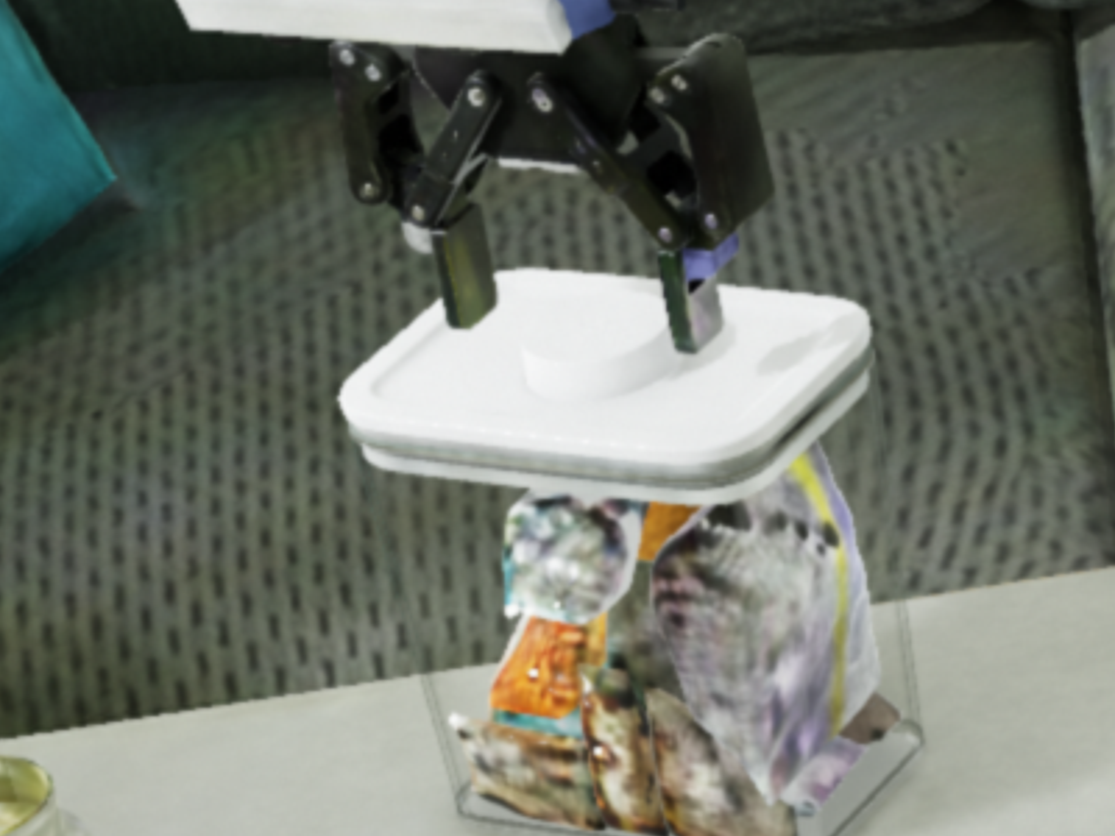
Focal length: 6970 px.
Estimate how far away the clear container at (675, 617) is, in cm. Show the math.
True size ≈ 16.2 cm
Edge pixels: (420, 675), (905, 600)
Apparent size = √((905 − 420)² + (675 − 600)²) = 491 px
Distance = focal length × true size / apparent size = 6970 × 16.2 / 491 = 230.0 cm
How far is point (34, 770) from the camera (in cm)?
229.1
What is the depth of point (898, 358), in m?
2.713
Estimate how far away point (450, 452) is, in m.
2.236
